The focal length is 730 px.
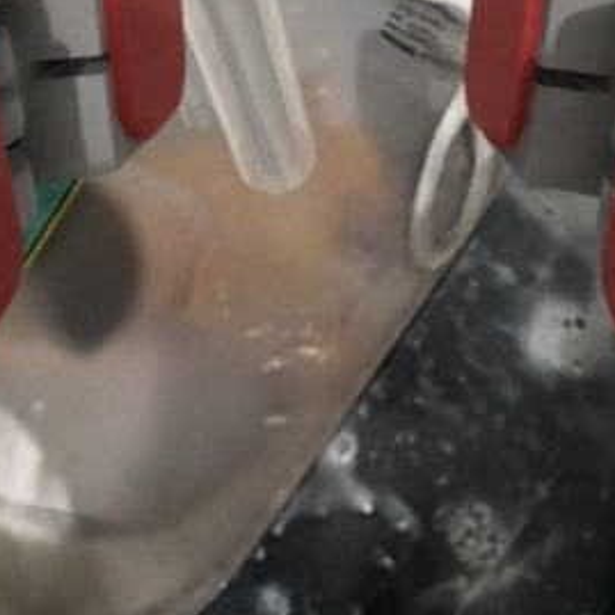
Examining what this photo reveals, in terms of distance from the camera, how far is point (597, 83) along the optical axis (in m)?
0.101

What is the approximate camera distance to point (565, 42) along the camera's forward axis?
3.85 inches

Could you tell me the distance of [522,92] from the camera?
105 mm

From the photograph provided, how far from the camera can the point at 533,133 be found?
4.20 inches

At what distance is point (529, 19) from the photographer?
0.099m

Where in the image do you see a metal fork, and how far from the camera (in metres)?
(462, 30), 0.294 metres

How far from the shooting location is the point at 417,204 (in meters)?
0.321

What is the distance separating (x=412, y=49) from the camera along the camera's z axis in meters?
0.294
